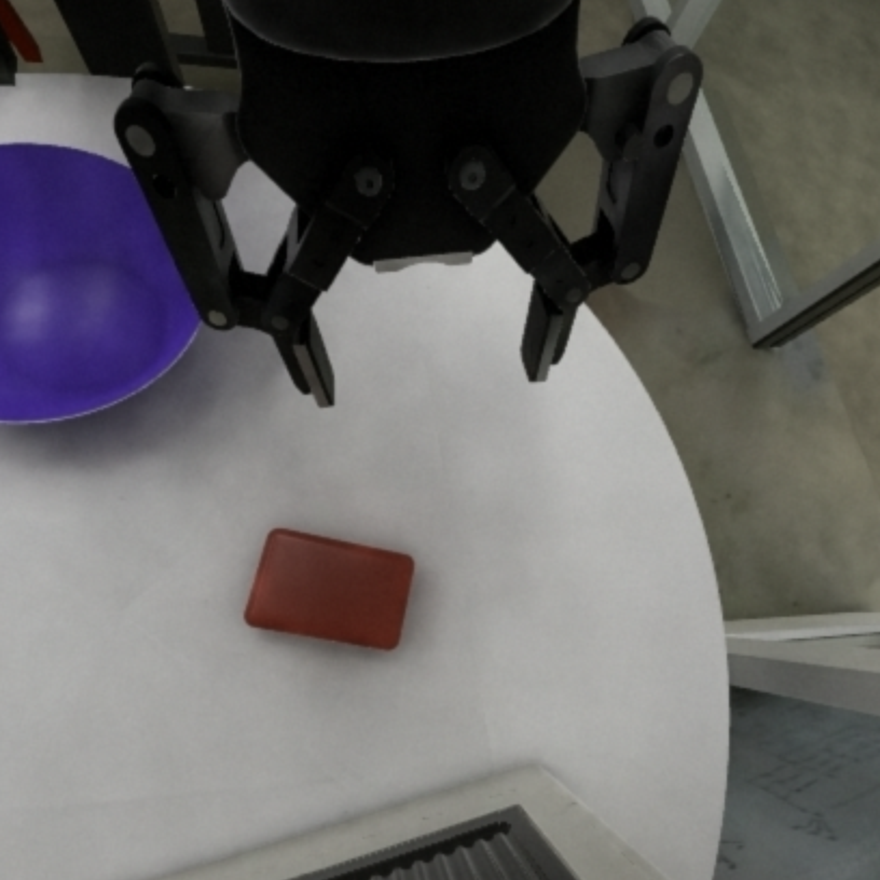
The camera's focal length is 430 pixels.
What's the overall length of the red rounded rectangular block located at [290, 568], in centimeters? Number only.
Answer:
9.8
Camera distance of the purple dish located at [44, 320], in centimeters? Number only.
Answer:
31.3
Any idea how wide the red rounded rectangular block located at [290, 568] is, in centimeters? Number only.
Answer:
6.3
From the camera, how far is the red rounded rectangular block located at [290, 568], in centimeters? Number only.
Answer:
27.5
